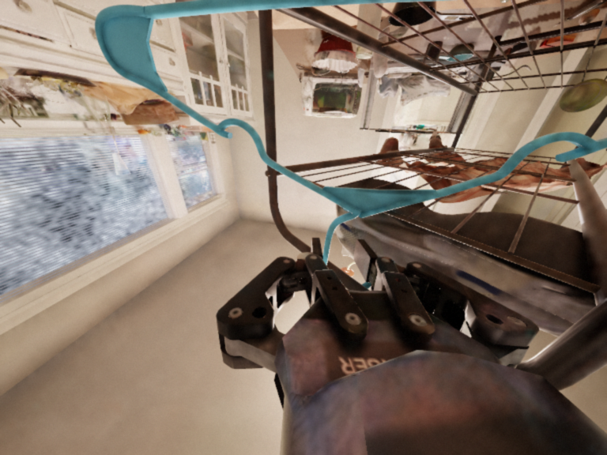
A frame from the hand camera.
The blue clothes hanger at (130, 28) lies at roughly 0.13 m from the camera.
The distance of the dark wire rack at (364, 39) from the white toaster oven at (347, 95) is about 0.96 m.
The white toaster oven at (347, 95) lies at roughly 1.07 m from the camera.
